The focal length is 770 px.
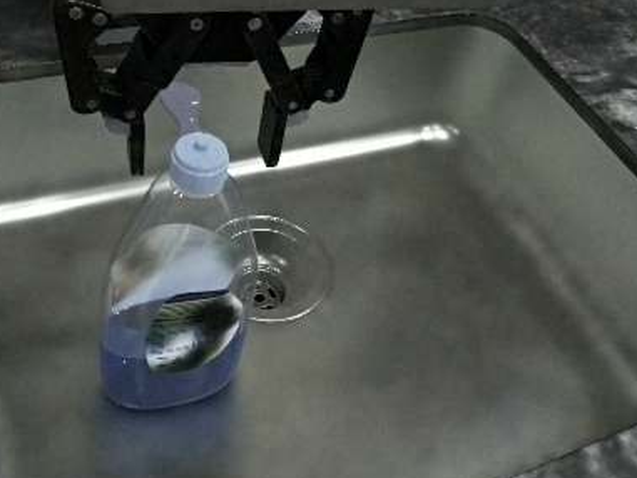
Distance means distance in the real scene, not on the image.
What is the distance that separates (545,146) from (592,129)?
61 millimetres

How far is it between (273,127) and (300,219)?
0.320 m

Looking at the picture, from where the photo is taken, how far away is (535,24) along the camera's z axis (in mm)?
722

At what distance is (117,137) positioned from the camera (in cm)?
64.4

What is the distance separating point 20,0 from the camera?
601 mm

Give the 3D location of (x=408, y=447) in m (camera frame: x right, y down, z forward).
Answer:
(0.067, 0.156, 0.575)

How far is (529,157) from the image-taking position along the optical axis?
0.730 metres

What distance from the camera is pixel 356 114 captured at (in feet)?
2.475

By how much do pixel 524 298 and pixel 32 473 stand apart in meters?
0.430

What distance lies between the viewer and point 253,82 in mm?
664

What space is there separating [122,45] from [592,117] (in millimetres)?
390

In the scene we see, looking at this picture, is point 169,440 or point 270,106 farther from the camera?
point 169,440

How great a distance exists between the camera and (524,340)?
0.662 m

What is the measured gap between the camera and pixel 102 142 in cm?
64.1

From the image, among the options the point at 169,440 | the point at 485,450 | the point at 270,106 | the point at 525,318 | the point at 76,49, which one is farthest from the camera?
the point at 525,318

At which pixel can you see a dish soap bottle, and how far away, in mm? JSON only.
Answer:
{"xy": [166, 355], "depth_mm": 509}

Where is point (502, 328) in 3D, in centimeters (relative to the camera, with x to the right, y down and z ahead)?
(15.9, 7.7, 66.6)

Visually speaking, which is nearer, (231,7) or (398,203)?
(231,7)
